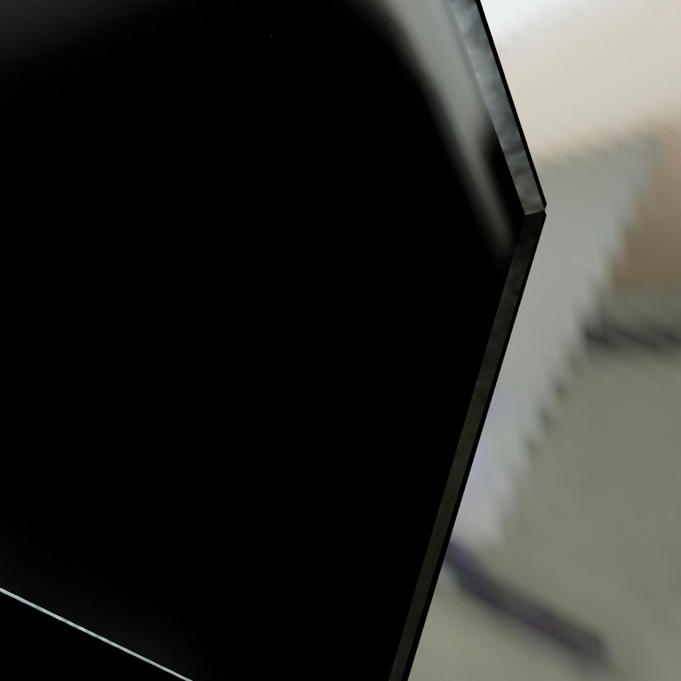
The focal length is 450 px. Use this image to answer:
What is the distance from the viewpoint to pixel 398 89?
2.341 meters

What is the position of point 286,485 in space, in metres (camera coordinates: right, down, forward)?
(-0.180, 0.482, 1.495)

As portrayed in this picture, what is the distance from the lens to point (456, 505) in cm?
223.4

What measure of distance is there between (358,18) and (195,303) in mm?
1698

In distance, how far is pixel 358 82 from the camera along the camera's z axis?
2059mm

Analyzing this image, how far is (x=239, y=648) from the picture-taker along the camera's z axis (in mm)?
1299

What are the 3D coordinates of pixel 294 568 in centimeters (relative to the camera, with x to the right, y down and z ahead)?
(-15.1, 75.5, 148.9)

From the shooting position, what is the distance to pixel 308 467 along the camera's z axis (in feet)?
5.185

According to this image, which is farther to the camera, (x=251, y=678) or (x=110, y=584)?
(x=251, y=678)

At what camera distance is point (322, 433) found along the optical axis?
1.652 metres

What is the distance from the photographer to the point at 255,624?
53.16 inches

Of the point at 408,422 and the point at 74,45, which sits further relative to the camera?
the point at 408,422

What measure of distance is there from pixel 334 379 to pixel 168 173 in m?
0.900

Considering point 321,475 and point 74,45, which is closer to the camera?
point 74,45

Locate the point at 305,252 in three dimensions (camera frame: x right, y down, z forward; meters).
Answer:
(-0.130, -0.328, 1.675)

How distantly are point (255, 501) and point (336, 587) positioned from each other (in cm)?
52.5

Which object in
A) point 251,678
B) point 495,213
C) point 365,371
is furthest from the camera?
point 495,213

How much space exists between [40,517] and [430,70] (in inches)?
112.54

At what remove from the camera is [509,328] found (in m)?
2.937

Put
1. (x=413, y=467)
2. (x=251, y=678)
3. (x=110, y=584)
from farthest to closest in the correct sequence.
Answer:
(x=413, y=467), (x=251, y=678), (x=110, y=584)

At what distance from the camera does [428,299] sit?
2374 millimetres

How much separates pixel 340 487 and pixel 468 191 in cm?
212.5

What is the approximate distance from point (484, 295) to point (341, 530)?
6.193ft
